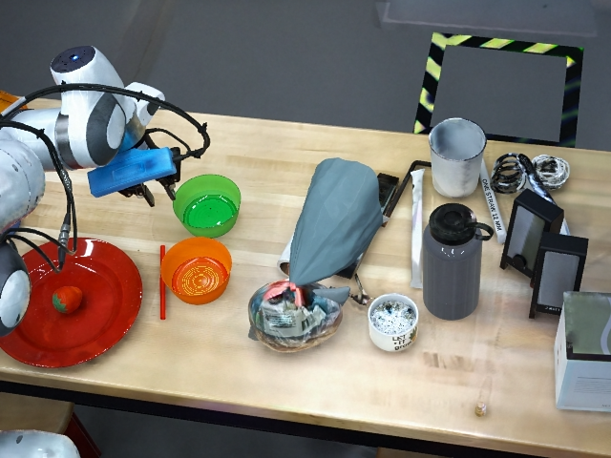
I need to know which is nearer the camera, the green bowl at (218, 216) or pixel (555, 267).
pixel (555, 267)
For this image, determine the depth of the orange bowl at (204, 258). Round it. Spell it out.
one hundred ninety centimetres
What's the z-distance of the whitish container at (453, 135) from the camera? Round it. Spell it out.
one hundred ninety-three centimetres
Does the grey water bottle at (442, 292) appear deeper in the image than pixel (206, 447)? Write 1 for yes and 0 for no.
0
